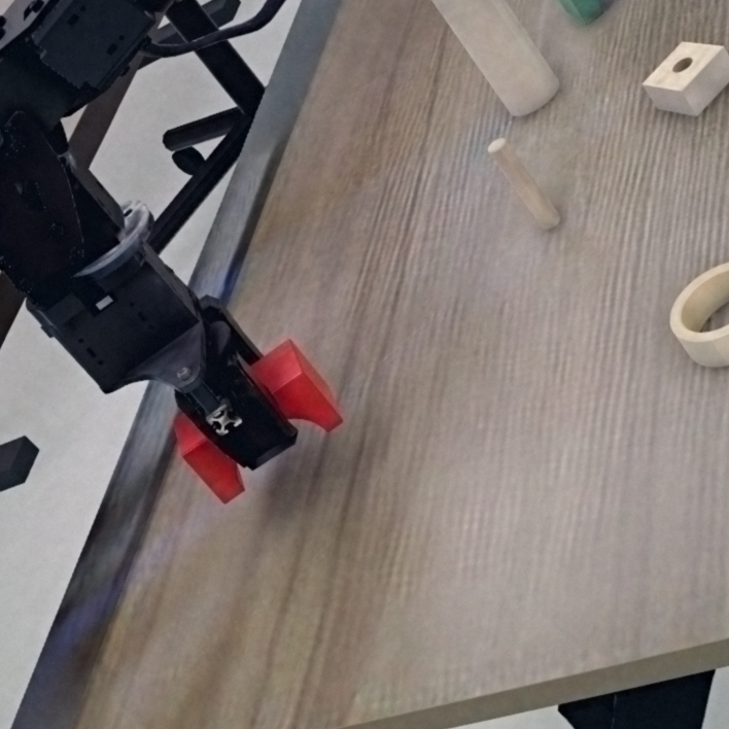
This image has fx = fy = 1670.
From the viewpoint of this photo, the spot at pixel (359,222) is 0.855 m away.
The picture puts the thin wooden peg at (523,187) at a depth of 0.730 m.
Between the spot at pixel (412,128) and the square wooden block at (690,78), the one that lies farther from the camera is the spot at pixel (412,128).
